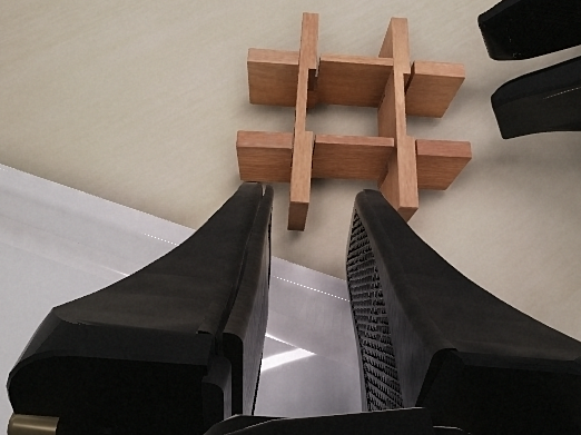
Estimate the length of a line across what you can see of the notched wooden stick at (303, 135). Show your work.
Real span ≈ 7.7 cm
Opposite edges: (297, 230), (312, 13)
Span in the image = √((312 - 297)² + (230 - 13)²) = 218 px
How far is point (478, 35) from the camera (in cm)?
20.0
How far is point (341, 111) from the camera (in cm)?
18.3
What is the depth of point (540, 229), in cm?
16.8
